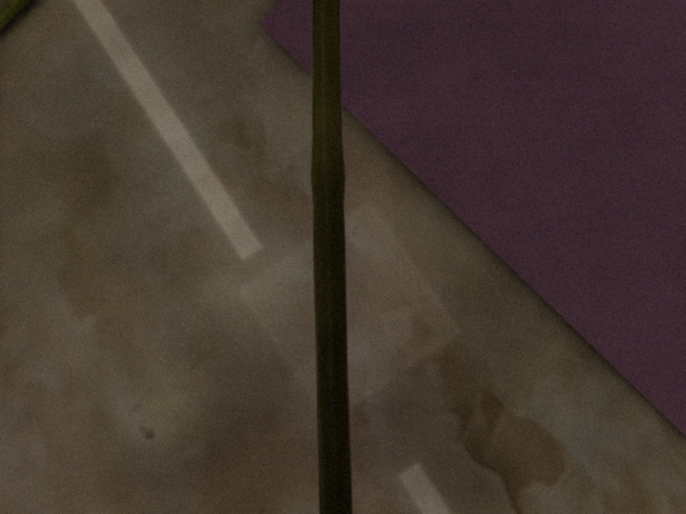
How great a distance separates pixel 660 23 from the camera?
246 millimetres

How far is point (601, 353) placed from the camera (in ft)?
0.796

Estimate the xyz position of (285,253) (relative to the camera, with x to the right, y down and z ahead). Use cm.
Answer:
(-2.0, -0.1, 24.5)

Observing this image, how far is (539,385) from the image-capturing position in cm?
24.5

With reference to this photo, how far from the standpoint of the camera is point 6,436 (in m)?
0.240

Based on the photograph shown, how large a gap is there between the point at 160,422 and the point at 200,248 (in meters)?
0.063

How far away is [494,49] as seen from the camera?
0.246 meters

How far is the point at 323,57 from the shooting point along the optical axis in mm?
90

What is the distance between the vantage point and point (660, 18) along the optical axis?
0.246 meters

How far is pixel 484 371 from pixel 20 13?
8.27 inches

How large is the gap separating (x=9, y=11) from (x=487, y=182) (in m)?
0.178

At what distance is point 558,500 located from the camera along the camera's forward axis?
24.3cm

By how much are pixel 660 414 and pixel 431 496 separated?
8.7 centimetres

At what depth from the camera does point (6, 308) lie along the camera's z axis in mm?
242

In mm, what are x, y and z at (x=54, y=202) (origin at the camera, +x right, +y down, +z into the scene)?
(-102, -19, 245)

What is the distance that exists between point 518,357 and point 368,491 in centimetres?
7.1

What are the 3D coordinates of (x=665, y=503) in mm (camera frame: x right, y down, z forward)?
(114, 87, 244)

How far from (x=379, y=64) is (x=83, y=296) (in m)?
0.133
